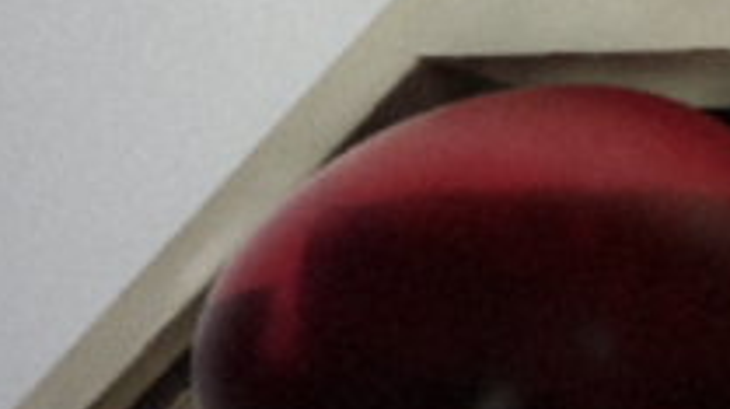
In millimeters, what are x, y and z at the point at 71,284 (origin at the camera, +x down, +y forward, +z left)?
(17, 242, 61)

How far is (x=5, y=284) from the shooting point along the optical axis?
254 mm

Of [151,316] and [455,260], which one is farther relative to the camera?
[151,316]

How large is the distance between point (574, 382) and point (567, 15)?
46 millimetres

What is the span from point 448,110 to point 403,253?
0.025 m

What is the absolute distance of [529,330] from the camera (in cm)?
9.2

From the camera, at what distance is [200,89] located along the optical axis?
0.732 ft

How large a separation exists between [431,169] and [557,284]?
0.019m

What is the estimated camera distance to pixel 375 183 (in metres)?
0.108

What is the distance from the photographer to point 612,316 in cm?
9.2

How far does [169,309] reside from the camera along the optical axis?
0.497 feet

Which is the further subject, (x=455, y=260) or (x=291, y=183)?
(x=291, y=183)

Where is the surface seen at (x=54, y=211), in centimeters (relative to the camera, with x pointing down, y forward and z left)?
(0.1, 24.6, 6.6)

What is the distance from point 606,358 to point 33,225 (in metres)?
0.184

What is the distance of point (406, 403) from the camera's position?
92 mm

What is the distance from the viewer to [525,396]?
90mm
